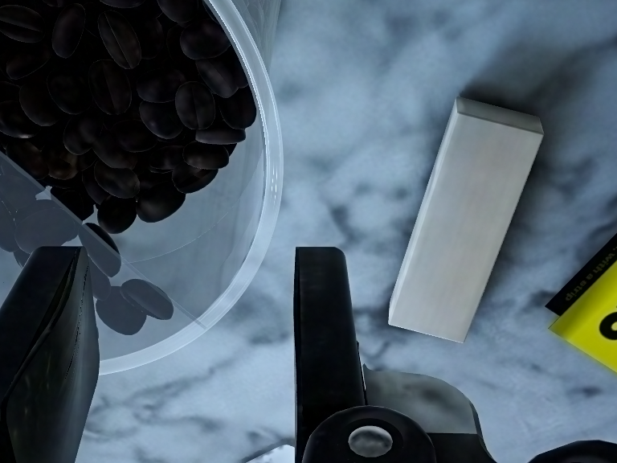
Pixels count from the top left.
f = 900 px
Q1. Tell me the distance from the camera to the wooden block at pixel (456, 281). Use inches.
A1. 11.1 inches

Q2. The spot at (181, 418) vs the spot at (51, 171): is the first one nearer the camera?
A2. no

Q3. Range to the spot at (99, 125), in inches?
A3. 7.5 inches

